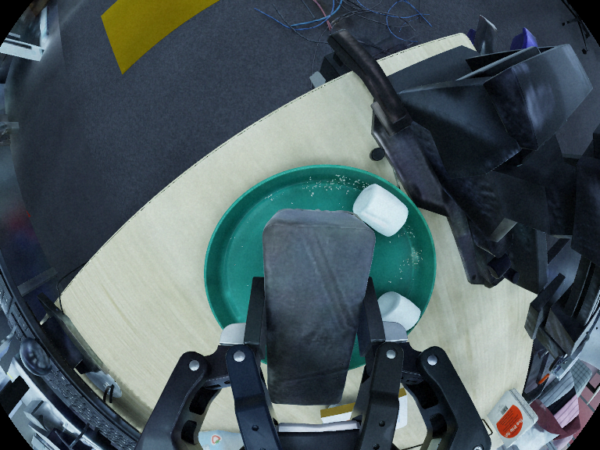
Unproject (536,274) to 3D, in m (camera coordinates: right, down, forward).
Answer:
(0.204, 0.043, 0.132)

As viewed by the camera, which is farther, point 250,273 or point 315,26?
point 315,26

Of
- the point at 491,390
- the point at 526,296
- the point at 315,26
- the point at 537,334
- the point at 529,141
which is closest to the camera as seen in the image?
the point at 529,141

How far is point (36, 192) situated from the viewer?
0.91 meters

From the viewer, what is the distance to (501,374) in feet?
0.80

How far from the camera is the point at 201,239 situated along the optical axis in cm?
18.7

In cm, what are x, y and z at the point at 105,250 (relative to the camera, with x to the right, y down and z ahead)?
(-20.0, 2.6, 19.0)

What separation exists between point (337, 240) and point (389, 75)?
13.9 centimetres

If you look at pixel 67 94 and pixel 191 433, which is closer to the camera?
pixel 191 433

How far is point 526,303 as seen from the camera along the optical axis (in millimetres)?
210

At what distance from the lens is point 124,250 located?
19.0cm

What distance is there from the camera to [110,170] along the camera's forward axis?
895mm

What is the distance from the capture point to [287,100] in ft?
2.76

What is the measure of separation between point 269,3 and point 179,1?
1.535 ft

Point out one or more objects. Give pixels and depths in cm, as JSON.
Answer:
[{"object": "dark grey rectangular block", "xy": [300, 268], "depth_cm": 10.2}, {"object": "white marshmallow", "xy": [383, 210], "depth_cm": 14.7}, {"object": "black keyboard", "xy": [117, 424], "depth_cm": 18.6}]

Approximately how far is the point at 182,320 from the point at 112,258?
98 millimetres

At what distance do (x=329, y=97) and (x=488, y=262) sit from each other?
0.19 metres

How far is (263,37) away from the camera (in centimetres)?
77.2
